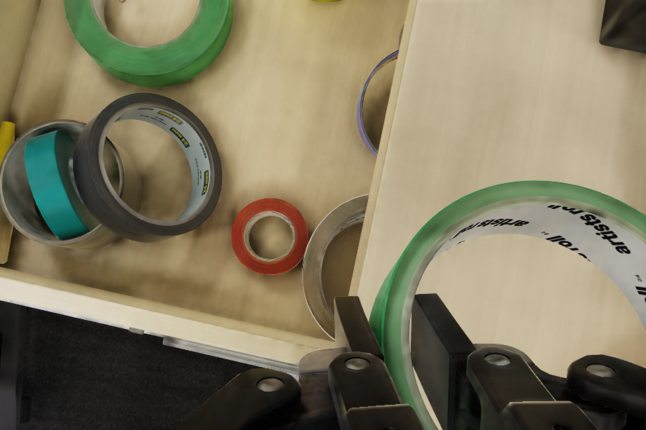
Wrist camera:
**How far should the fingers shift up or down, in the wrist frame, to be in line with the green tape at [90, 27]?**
Moving 95mm up aligns it.

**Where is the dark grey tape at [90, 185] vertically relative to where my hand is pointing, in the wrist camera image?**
1mm up relative to the gripper axis.

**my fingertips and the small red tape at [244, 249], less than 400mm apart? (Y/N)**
Y

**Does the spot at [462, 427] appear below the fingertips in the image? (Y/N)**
Y.

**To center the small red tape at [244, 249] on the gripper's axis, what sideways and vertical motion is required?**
Go 50mm left and 52mm down.

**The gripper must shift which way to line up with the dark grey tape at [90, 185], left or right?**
Left, that's it.

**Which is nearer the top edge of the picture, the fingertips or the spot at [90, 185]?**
The spot at [90, 185] is closer to the top edge than the fingertips.

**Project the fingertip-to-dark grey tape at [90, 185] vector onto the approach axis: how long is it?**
200mm along the approach axis.

